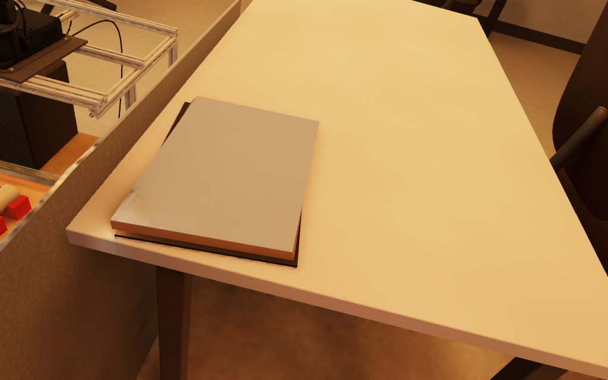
Length of the straight line joining the grey slab at (236,206) and point (27,282)? 244mm.
The red block at (22,205): less than 1000mm from camera? Yep.
What depth would a depth sensor at the camera report for the grey slab at (236,206)? 532mm.
Point (29,166) — depth? 1217mm.
How far off is point (281,137) from whoever took this picture? 665mm.
Who is nearer to the camera, point (582,209) or point (81,60)? Point (582,209).
what is distance of point (27,282) to the camera 470mm.
How far away does point (605,31) sit from the point where this was shot? 997mm.
